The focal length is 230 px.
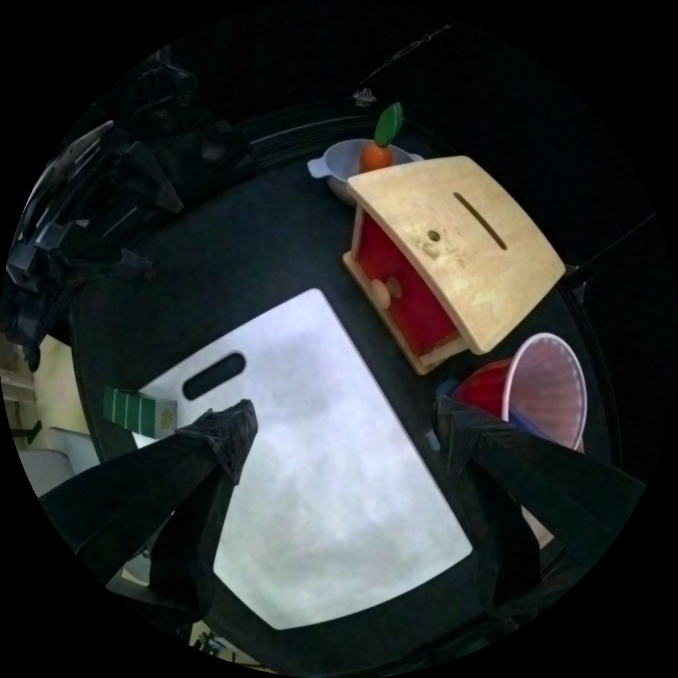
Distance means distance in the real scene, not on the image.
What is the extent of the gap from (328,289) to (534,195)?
0.354m

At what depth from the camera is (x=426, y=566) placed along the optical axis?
0.524ft

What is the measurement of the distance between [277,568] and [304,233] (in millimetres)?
380

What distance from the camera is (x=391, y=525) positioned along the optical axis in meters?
0.175

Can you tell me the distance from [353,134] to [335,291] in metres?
0.336

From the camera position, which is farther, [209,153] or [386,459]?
[209,153]

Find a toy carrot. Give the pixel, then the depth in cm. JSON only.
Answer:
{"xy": [384, 128], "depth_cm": 17.2}

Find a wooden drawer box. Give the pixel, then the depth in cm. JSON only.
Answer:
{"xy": [417, 242], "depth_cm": 12.8}

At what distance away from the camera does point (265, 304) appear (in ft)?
0.760

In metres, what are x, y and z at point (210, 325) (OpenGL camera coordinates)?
(-0.137, 0.014, -0.225)

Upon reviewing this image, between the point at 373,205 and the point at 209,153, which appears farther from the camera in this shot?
the point at 209,153

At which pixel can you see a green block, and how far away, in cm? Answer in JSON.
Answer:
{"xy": [120, 400], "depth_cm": 15.9}

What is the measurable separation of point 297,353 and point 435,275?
139 millimetres

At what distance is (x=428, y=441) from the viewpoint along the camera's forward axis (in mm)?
203

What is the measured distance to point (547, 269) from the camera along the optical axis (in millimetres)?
130

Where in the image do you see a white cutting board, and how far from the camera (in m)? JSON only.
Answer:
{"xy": [321, 483], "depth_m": 0.186}

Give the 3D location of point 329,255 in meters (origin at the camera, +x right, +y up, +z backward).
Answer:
(-0.011, 0.091, -0.247)

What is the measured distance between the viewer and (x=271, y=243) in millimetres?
250

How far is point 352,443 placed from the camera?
196mm

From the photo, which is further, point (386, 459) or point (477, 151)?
point (477, 151)

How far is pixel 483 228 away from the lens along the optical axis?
13.4 cm
